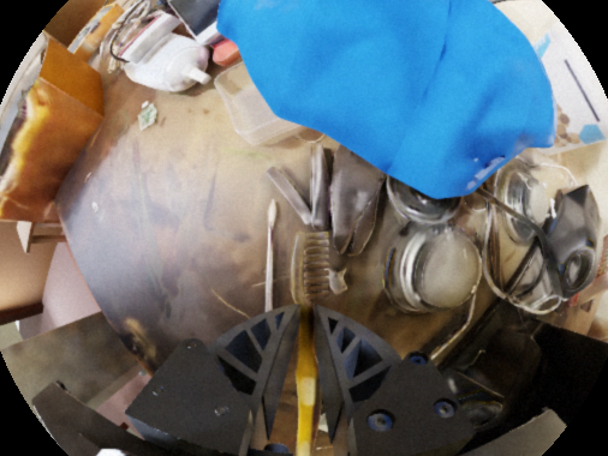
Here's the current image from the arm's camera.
### Is the spot at pixel (240, 306) in front of the squat round cylinder at (411, 261), as seen from the camera?
No.

### the depth at the spot at pixel (155, 161)?
15.2cm.

### what depth is the spot at pixel (523, 201) at
12.7cm.

### How far away does the white squeeze bottle at (174, 55) sit from the point where this was shot?
11.8cm.

